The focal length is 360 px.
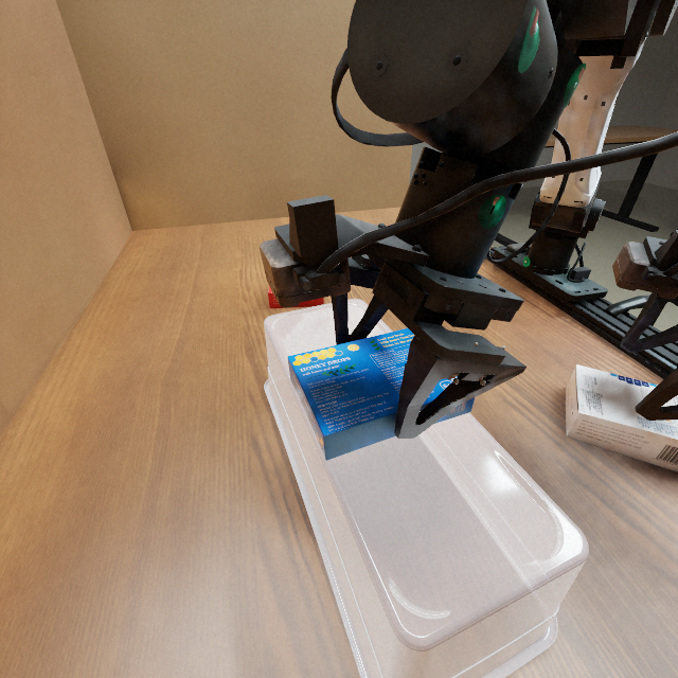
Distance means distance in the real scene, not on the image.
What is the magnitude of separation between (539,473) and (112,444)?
415mm

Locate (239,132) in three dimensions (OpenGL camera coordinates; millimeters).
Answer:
(-239, 497, -859)

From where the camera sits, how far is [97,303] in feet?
1.965

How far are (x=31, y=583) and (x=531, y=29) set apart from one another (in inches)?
16.33

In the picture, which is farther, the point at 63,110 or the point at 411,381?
the point at 63,110

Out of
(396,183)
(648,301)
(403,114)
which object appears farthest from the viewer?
(396,183)

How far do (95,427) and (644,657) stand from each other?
486 mm

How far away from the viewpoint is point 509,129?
0.460 feet

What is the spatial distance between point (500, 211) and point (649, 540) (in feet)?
0.954

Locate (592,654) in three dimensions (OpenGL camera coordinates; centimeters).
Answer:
(15.9, -19.8, -22.3)

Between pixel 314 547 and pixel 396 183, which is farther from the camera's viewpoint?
pixel 396 183

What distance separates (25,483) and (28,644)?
14.3cm

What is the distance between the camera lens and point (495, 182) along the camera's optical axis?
16.6 centimetres

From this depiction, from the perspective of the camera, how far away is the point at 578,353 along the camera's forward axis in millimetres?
475

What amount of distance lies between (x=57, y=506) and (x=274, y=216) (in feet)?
2.744

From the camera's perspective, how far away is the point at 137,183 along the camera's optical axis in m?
0.858

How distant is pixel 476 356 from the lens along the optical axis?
171mm

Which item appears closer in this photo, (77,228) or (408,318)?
(408,318)

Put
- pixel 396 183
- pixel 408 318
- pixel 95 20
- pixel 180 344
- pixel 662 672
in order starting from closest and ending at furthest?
pixel 408 318 → pixel 662 672 → pixel 180 344 → pixel 95 20 → pixel 396 183

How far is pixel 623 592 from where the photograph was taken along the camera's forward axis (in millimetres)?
250

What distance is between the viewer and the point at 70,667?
8.66 inches

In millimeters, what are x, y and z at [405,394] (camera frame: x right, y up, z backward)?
(37, -31, -197)

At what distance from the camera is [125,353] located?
48.4 cm
